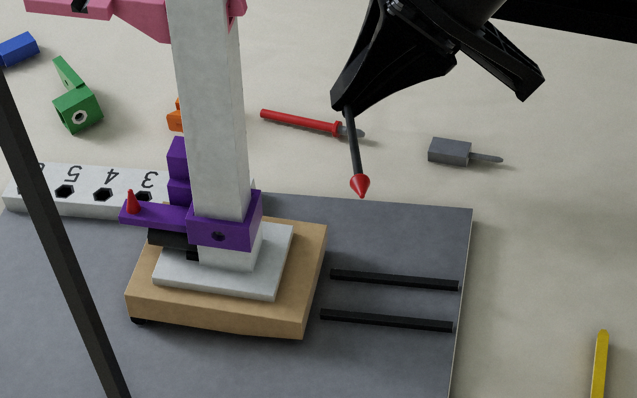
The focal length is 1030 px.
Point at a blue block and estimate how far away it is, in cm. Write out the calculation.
Location: (20, 46)
Endpoints: (11, 38), (21, 61)
Span in pixels = sqrt((21 - 11)^2 + (61 - 38)^2) = 25 px
Real span: about 2.0 cm
Distance from the camera = focal length * real span / span in pixels = 1030 * 2.0 / 25 = 82.4 cm
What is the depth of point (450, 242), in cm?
61.1
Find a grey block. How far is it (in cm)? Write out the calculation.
Location: (442, 146)
Endpoints: (428, 148), (503, 160)
Span in pixels = sqrt((503 - 428)^2 + (160 - 148)^2) = 76 px
Real span: about 4.8 cm
Distance from the camera = focal length * real span / span in pixels = 1030 * 4.8 / 76 = 65.1 cm
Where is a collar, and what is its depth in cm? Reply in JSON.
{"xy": [162, 219], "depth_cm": 56.4}
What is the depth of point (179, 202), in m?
0.570
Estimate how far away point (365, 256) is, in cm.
60.9
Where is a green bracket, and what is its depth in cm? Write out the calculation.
Location: (81, 114)
Endpoints: (52, 103), (85, 84)
Span in pixels = sqrt((85 - 52)^2 + (103 - 84)^2) = 38 px
Real span: about 2.6 cm
Distance from the camera = focal length * real span / span in pixels = 1030 * 2.6 / 38 = 70.5 cm
